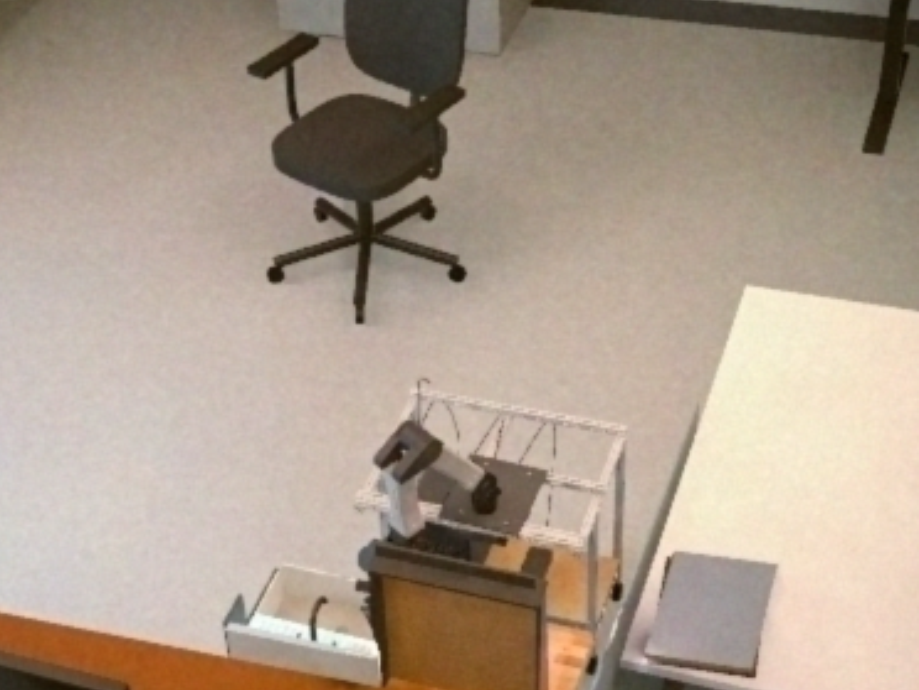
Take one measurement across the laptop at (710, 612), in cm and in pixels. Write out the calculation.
Physical size ≈ 20.7 cm
Opposite edges: (659, 602), (762, 623)
Size in pixels = √((762 - 659)² + (623 - 602)²) = 105 px
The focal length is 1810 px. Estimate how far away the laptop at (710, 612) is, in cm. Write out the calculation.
Depth = focal length · physical size / size in pixels = 1810 · 20.7 / 105 = 356.8 cm
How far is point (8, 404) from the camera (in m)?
5.535
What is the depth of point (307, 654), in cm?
382.8
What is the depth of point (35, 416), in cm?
547.7
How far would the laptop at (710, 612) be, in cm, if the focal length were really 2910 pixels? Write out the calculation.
Depth = focal length · physical size / size in pixels = 2910 · 20.7 / 105 = 573.7 cm
